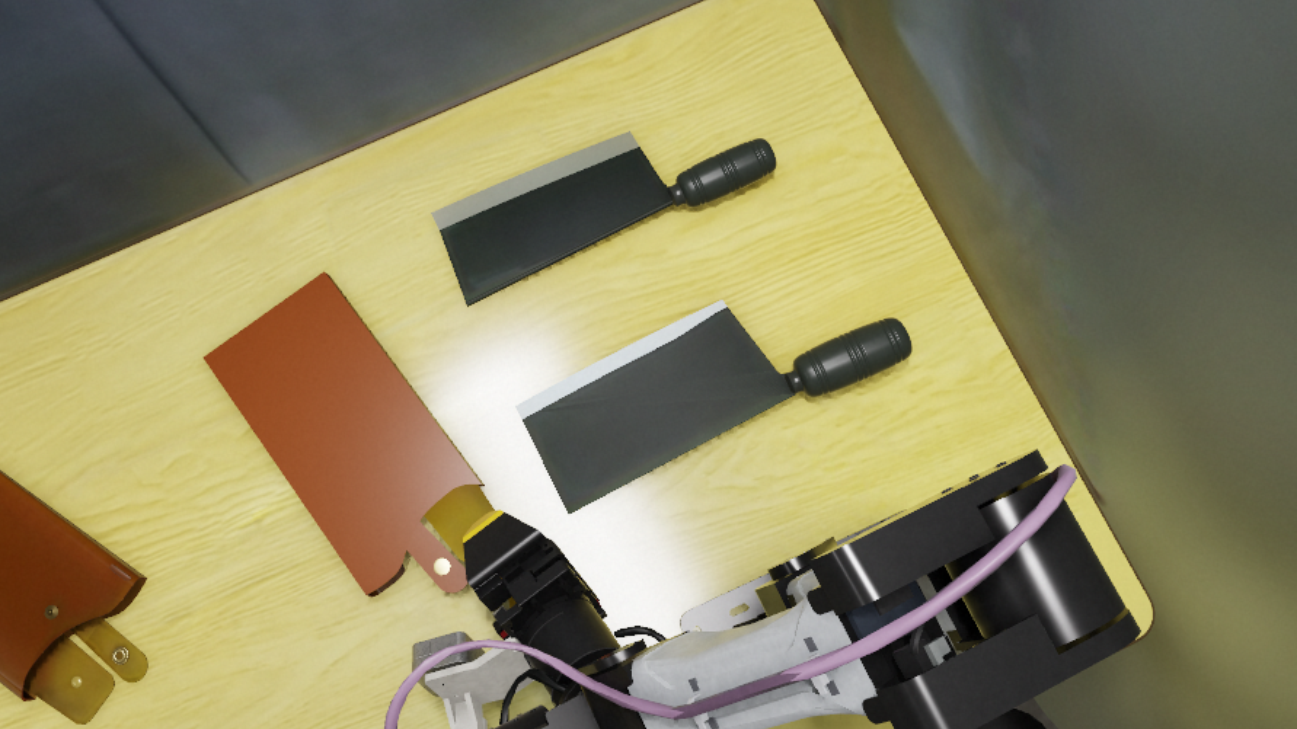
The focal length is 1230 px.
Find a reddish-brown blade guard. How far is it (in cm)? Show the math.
Pixel: (294, 377)
Endpoints: (264, 314), (461, 590)
Apparent size = √((461 - 264)² + (590 - 314)²) = 339 px
True size ≈ 26.8 cm
Depth = focal length × true size / apparent size = 1230 × 26.8 / 339 = 97.2 cm
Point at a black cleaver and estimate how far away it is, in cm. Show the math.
Pixel: (492, 251)
Endpoints: (585, 148), (620, 229)
Apparent size = √((620 - 585)² + (229 - 148)²) = 88 px
True size ≈ 7.5 cm
Depth = focal length × true size / apparent size = 1230 × 7.5 / 88 = 104.8 cm
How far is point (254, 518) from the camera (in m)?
0.953
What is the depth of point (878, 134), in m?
1.016
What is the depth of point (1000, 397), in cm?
96.2
